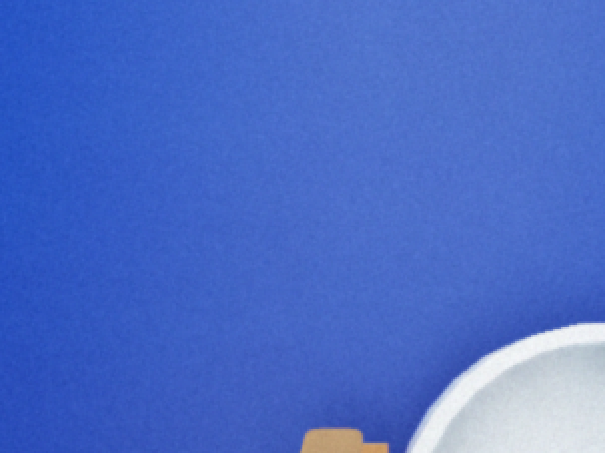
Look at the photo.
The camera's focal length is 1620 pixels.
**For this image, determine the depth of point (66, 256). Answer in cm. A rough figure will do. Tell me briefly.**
Roughly 16 cm from the viewpoint.

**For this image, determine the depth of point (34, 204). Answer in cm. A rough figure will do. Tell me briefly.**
Roughly 16 cm from the viewpoint.

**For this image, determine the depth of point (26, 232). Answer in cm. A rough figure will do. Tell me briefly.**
Roughly 16 cm from the viewpoint.

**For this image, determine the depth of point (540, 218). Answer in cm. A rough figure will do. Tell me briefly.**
Roughly 16 cm from the viewpoint.

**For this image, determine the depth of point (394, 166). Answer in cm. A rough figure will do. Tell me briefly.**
Roughly 16 cm from the viewpoint.

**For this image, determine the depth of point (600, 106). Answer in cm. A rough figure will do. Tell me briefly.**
Roughly 16 cm from the viewpoint.

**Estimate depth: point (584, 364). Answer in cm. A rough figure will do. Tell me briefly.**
Point (584, 364) sits about 13 cm away.

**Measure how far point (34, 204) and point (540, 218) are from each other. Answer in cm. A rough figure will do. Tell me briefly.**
roughly 5 cm

